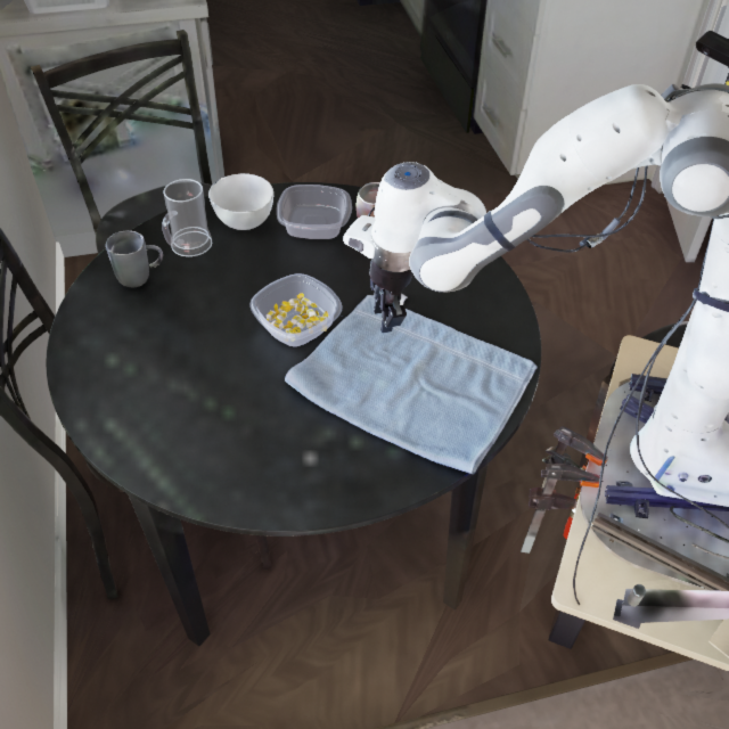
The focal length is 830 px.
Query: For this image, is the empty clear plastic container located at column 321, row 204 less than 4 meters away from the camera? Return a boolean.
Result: true
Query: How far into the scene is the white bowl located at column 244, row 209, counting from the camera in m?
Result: 2.09 meters
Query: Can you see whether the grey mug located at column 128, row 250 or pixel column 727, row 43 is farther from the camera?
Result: the grey mug located at column 128, row 250
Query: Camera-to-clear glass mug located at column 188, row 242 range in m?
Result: 1.94 meters
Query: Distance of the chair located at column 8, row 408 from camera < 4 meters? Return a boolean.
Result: true
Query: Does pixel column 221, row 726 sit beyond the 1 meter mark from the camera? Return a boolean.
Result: true
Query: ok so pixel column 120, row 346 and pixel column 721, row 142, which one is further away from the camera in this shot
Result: pixel column 120, row 346
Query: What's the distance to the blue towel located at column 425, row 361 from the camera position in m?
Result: 1.73 meters
